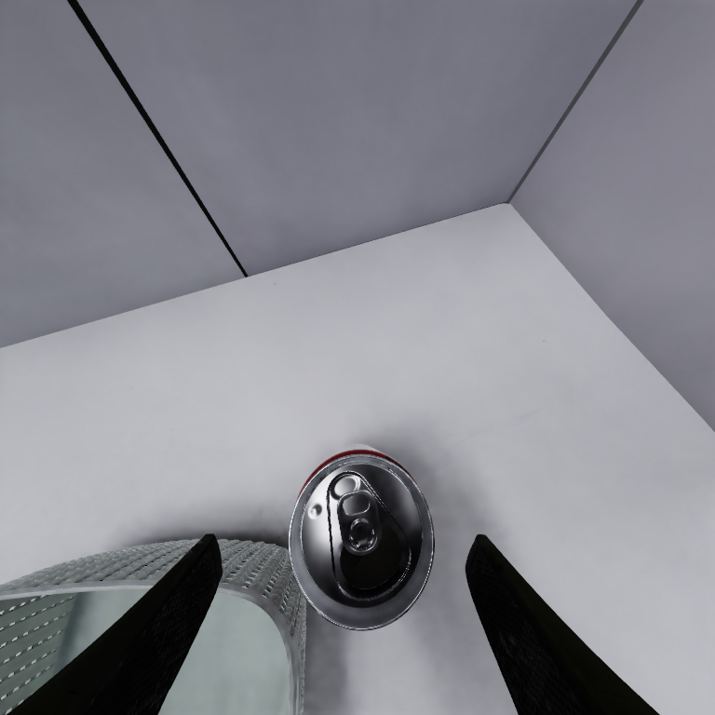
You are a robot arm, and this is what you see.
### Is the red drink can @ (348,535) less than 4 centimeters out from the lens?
No.

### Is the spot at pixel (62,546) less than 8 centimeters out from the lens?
No.

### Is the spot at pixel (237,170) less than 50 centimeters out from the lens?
Yes.

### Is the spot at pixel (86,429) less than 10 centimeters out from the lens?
No.

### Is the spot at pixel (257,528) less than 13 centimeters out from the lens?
No.

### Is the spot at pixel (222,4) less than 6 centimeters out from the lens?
No.

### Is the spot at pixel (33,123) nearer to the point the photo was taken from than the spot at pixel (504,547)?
Yes.

